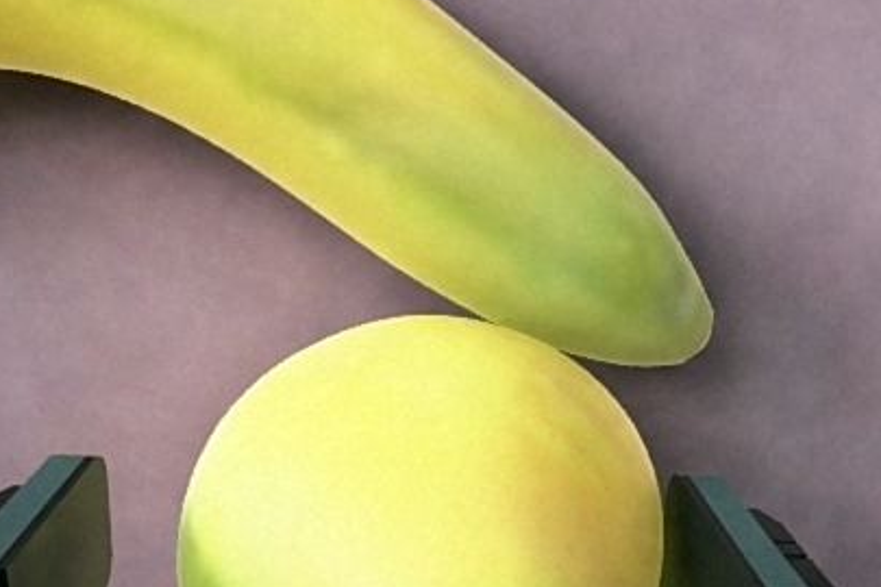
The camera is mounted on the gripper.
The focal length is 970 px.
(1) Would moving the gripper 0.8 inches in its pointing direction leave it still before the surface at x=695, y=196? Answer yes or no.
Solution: Yes.
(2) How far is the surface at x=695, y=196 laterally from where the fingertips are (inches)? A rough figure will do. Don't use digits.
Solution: Right by two inches.
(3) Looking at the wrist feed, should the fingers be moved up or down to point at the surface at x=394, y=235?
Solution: Up.
